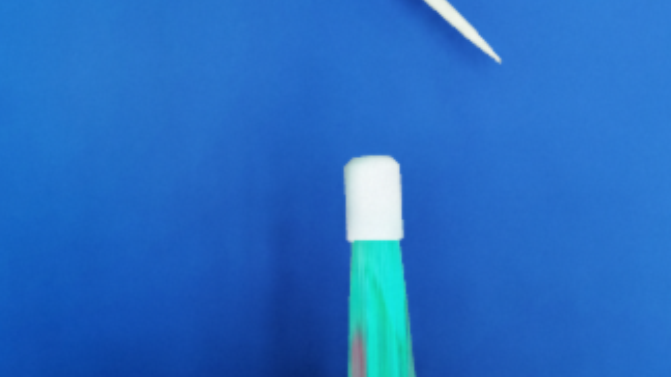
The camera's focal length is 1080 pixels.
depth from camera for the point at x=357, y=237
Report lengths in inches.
4.1
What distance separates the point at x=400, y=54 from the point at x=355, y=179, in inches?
2.3
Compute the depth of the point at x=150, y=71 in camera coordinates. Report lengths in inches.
6.4
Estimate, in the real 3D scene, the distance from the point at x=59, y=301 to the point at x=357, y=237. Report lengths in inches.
2.9
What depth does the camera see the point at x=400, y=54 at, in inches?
6.3
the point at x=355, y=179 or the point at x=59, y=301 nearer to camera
point at x=355, y=179
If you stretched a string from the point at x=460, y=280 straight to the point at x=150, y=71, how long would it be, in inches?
2.2
